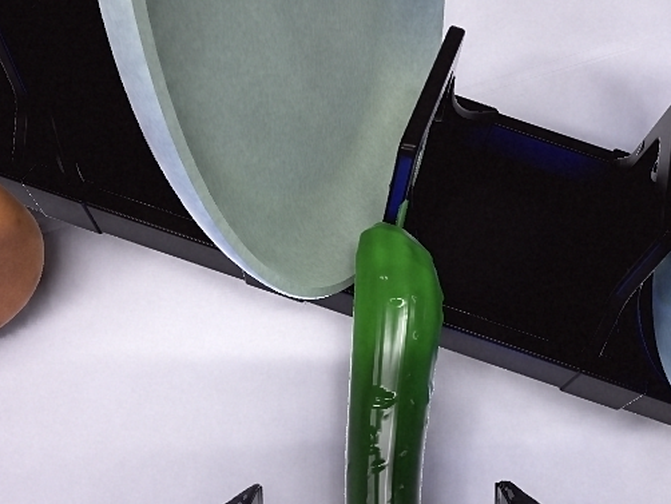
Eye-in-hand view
closest to lens, the green vegetable located at [405, 292] or the surface at [313, 202]	the green vegetable located at [405, 292]
closer one (the surface at [243, 324], the surface at [667, 32])	the surface at [243, 324]
the green vegetable located at [405, 292] to the surface at [386, 70] straight line	0.12 m
Distance (the surface at [313, 202], the surface at [243, 324])	0.06 m
the surface at [587, 39] range from camera	0.35 m
the surface at [575, 297] z-depth	0.24 m
front-most of the surface at [440, 63], the surface at [386, 70]	the surface at [440, 63]
